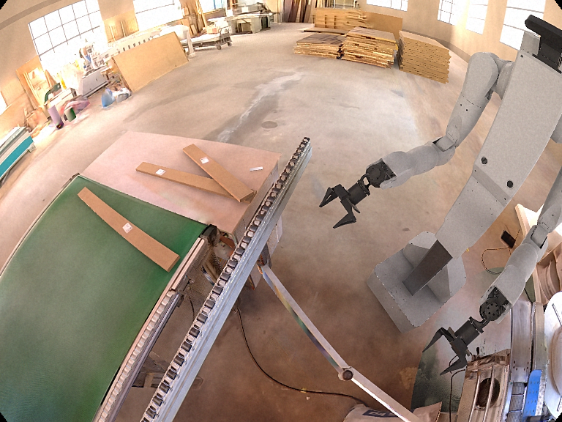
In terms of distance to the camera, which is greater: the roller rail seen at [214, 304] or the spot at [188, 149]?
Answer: The spot at [188, 149], I'd say.
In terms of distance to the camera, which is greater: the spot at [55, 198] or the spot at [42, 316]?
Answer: The spot at [55, 198], I'd say.
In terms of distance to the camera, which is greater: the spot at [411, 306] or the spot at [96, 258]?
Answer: The spot at [411, 306], I'd say.
